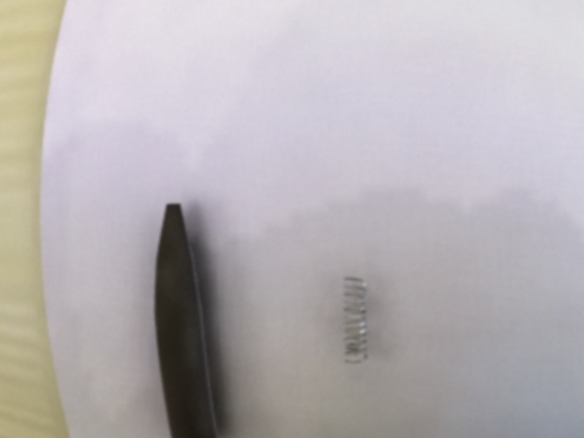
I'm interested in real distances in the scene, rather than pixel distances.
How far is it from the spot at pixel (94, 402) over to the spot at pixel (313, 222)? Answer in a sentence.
The distance of the spot at pixel (94, 402) from the spot at pixel (313, 222) is about 7.4 cm.

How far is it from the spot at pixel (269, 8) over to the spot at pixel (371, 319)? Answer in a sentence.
The distance of the spot at pixel (269, 8) from the spot at pixel (371, 319) is about 7.0 cm.

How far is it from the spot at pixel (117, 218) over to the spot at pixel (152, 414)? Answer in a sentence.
The distance of the spot at pixel (117, 218) from the spot at pixel (152, 414) is about 4.6 cm.

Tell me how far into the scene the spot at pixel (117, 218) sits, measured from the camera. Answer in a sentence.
Measured from the camera, the spot at pixel (117, 218) is 9.4 cm away.

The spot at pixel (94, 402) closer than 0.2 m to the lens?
yep

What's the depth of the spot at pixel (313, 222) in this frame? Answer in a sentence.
The spot at pixel (313, 222) is at a depth of 8.3 cm.

